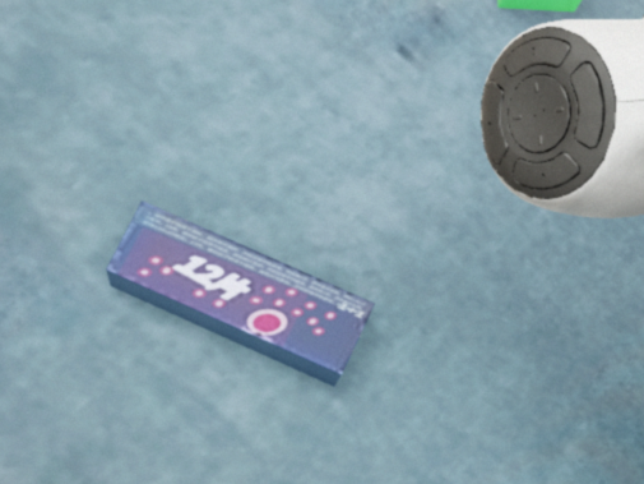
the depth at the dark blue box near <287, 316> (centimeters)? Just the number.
66.1
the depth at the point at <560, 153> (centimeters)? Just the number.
41.1
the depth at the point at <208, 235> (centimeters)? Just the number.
67.2
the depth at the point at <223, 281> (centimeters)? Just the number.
66.3
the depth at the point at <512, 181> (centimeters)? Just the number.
42.8
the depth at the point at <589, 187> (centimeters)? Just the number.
40.2
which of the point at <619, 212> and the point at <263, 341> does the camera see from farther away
point at <263, 341>
